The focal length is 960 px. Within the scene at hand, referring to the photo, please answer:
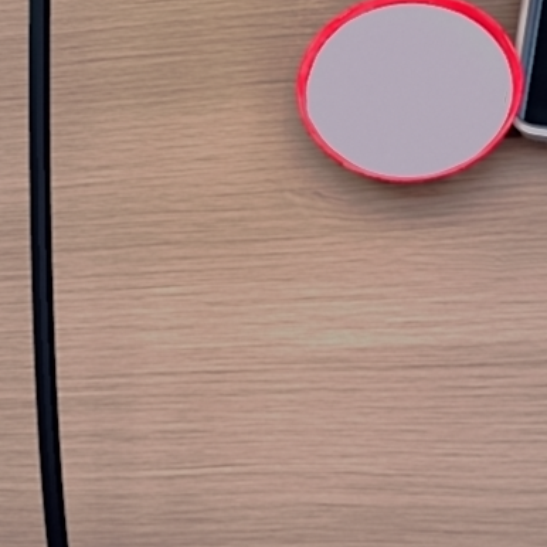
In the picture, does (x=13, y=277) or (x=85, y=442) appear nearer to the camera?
(x=85, y=442)

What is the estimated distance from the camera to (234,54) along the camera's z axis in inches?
26.39

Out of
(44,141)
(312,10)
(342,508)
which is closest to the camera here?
(44,141)

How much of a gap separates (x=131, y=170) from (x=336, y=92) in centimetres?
14.8

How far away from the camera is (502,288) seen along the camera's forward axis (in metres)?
0.579

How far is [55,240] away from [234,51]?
0.183 m

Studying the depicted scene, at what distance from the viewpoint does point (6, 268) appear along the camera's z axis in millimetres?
632

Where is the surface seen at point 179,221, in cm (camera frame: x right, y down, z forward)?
(-6.2, -3.4, 62.7)

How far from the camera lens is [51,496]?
0.440 m

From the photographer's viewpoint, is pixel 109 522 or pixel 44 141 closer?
pixel 44 141

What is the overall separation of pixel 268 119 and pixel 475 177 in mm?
143

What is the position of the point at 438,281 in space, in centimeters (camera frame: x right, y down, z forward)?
(10.0, 0.4, 58.7)

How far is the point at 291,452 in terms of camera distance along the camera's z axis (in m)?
0.561

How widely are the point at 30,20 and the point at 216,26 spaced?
10.78 inches

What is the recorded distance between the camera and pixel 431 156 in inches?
23.84

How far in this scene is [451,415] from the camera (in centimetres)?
55.6

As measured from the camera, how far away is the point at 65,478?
57.4 cm

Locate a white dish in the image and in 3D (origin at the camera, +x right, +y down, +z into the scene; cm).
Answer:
(360,105), at (5.8, -11.1, 63.0)
